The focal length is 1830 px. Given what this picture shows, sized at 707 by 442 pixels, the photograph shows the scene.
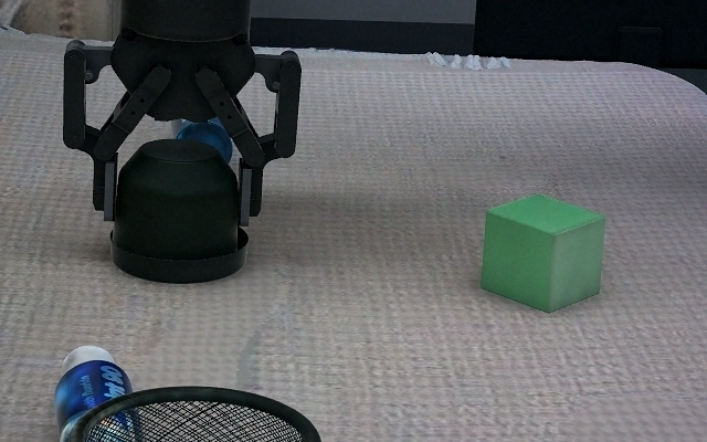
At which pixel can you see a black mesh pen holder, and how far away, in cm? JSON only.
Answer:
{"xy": [81, 432], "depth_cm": 65.3}

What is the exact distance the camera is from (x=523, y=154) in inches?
53.35

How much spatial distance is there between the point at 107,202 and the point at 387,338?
192 millimetres

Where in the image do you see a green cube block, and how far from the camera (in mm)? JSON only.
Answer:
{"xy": [537, 241], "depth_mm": 1052}

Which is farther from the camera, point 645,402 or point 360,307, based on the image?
point 360,307

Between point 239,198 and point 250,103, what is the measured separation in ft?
1.212

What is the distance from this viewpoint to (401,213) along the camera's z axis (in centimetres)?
121.2

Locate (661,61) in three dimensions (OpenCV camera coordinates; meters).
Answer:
(0.415, -0.216, 2.466)

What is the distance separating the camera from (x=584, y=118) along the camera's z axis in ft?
4.774

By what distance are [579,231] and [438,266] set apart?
103mm

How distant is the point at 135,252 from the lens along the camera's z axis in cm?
107.1

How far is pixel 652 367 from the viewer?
994 millimetres

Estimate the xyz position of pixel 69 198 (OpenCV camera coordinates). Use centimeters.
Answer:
(-18.8, -1.5, 120.5)

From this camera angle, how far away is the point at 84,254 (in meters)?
1.108

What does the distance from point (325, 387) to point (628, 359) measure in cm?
17.5

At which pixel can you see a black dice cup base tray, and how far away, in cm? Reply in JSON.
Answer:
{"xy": [188, 269], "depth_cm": 106.6}

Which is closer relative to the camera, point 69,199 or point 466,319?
point 466,319

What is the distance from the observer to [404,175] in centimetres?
129.2

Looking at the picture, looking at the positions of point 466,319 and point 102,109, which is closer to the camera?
point 466,319

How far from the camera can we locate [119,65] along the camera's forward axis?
41.37 inches
